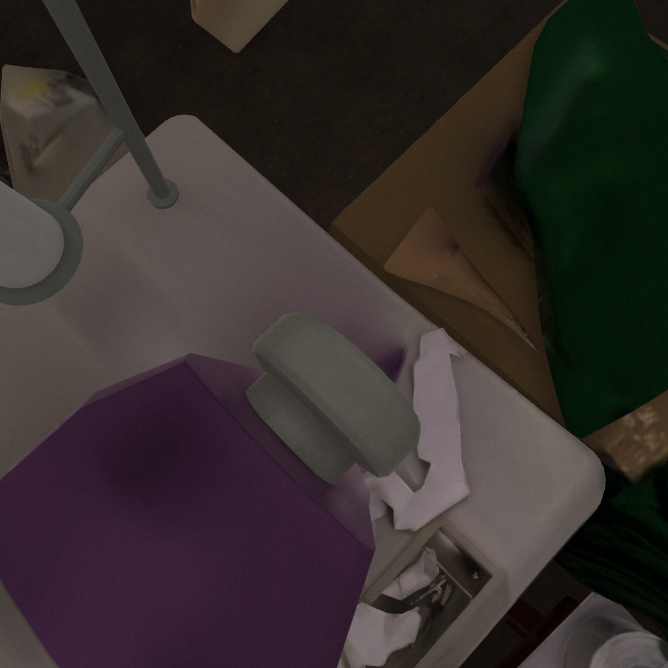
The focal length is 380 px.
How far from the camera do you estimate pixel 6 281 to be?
0.730 ft

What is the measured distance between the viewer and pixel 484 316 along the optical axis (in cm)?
45.7

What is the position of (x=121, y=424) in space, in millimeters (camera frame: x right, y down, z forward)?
(-61, 26, 97)

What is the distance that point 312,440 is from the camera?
0.131 metres

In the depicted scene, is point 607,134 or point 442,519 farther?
point 607,134

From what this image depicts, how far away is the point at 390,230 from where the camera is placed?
470mm

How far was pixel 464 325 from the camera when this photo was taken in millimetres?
451

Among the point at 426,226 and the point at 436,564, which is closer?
the point at 436,564

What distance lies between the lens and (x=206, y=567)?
0.293 ft

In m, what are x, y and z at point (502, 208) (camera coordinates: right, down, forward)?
(0.186, -0.142, 0.494)

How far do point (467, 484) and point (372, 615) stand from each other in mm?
130

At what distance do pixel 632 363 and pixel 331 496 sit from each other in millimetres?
413

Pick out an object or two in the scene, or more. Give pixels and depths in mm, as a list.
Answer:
- long white scrap (431, 387): 349 mm
- small white scrap (427, 566): 318 mm

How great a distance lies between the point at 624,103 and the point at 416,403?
1.472 feet

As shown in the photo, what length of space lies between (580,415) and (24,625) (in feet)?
1.488

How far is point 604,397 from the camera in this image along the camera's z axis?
0.414 meters

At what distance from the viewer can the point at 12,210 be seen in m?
0.201

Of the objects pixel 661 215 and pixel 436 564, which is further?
pixel 661 215
